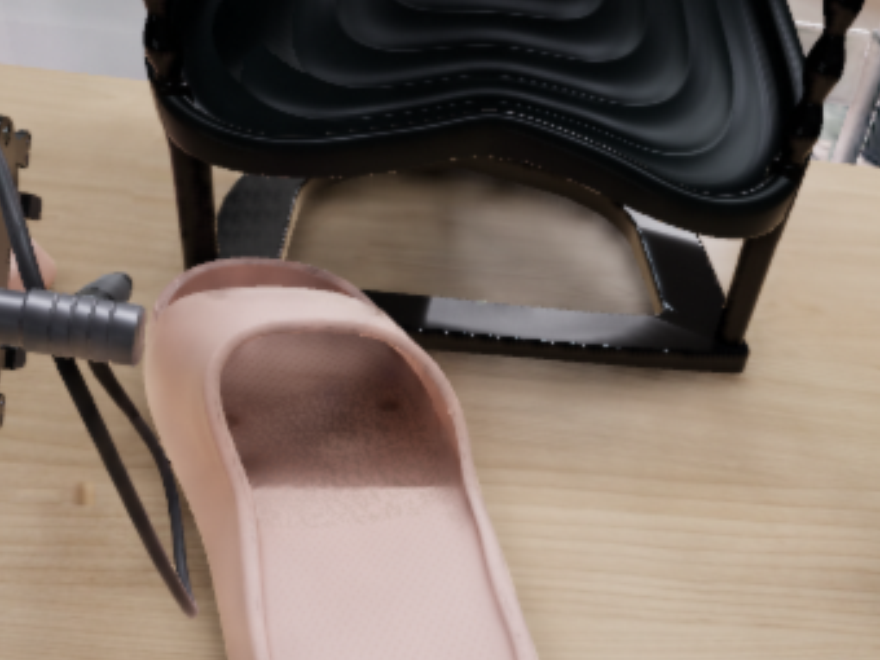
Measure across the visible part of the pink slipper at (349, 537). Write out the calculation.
Actual span ~ 9.1 cm
Edges: (212, 578), (483, 499)
Span in pixels = sqrt((483 - 212)**2 + (578 - 499)**2) = 282 px
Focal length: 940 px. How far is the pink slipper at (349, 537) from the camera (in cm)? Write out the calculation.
Distance = focal length * actual span / span in pixels = 940 * 9.1 / 282 = 30.3 cm
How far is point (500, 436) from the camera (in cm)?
39.7
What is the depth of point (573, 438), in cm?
40.3
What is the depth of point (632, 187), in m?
0.382
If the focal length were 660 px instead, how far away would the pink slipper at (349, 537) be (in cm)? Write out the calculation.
Distance = focal length * actual span / span in pixels = 660 * 9.1 / 282 = 21.3 cm
